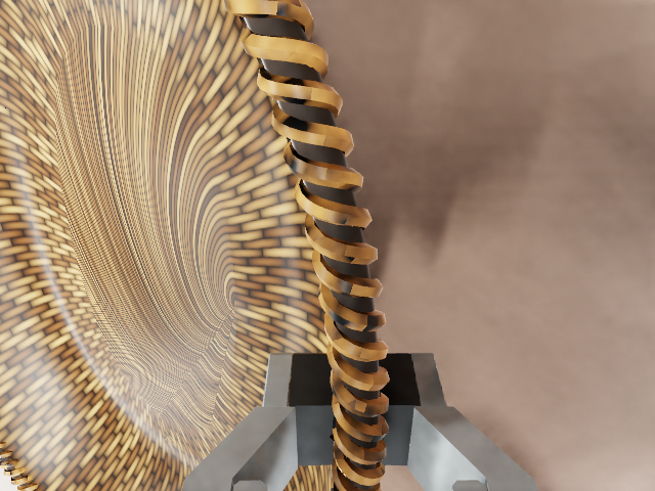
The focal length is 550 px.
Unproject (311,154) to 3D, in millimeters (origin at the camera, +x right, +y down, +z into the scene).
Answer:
(-2, -12, 75)

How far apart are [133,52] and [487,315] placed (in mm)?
113

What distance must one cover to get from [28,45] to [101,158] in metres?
0.04

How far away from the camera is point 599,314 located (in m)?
0.12

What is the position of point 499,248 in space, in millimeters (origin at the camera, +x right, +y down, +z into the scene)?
(40, 1, 126)

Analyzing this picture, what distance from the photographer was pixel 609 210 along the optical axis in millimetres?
110

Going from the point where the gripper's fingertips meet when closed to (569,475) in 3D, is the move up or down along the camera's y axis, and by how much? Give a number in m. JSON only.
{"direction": "down", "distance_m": 0.032}

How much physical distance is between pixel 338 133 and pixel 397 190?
0.06 m

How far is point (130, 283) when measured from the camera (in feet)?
0.64

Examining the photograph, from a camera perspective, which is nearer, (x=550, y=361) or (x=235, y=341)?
(x=550, y=361)

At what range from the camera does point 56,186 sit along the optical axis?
195mm

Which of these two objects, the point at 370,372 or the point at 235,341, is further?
the point at 235,341

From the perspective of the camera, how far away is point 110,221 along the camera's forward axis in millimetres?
185

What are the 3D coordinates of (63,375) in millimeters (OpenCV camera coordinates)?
(-121, 60, 252)

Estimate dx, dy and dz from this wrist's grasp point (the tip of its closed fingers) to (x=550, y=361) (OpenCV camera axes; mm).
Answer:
(49, 0, 7)

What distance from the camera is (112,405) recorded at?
0.828 feet

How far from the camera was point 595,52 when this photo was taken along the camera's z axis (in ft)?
0.32

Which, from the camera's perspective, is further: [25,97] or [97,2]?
[25,97]

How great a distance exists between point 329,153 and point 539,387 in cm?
9.5

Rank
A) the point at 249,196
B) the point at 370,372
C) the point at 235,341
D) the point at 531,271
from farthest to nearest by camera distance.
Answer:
1. the point at 235,341
2. the point at 249,196
3. the point at 531,271
4. the point at 370,372

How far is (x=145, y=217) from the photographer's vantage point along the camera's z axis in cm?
17.3

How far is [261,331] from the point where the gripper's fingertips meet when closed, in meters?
0.05

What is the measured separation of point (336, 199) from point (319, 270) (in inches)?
0.46

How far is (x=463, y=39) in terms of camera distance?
4.30 inches

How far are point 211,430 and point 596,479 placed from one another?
0.441 feet

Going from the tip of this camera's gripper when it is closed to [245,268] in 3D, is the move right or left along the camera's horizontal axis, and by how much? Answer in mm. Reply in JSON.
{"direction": "left", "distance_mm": 29}

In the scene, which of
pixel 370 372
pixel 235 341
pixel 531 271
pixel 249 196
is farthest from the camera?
pixel 235 341
